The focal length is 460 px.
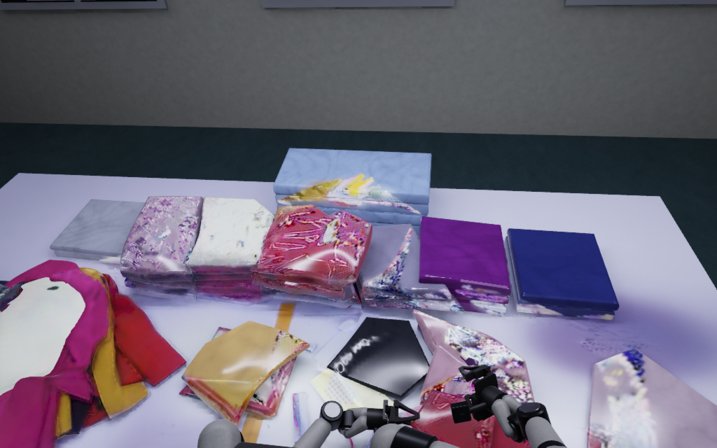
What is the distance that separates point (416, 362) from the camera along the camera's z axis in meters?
1.491

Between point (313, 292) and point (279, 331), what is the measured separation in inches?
7.29

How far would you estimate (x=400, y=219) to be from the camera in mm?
1962

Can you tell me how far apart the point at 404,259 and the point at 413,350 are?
0.366 meters

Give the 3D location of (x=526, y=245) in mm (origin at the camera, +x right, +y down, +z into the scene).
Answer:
(664, 84, 1814)

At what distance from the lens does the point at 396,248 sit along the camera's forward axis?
1.808m

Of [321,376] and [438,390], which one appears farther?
[321,376]

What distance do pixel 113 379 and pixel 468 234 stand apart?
1353 millimetres

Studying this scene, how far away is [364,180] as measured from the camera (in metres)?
1.948

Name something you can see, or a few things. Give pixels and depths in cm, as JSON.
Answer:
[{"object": "bagged blue garment", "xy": [583, 285], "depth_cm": 165.0}, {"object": "black packet", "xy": [398, 373], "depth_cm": 147.8}, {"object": "light blue slab", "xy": [392, 183], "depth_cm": 192.2}, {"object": "tan-yellow slab", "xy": [232, 387], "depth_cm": 142.9}, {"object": "magenta garment", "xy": [34, 407], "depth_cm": 137.2}]

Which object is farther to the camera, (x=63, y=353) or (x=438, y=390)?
(x=63, y=353)

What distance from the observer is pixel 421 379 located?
1449mm

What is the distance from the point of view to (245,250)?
1.740 metres

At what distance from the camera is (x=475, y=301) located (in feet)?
5.482

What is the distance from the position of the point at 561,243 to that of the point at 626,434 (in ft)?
2.365

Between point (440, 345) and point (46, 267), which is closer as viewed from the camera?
point (440, 345)

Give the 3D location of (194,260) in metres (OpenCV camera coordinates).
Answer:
(-0.612, 0.134, 1.713)

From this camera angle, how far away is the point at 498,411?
105.4cm
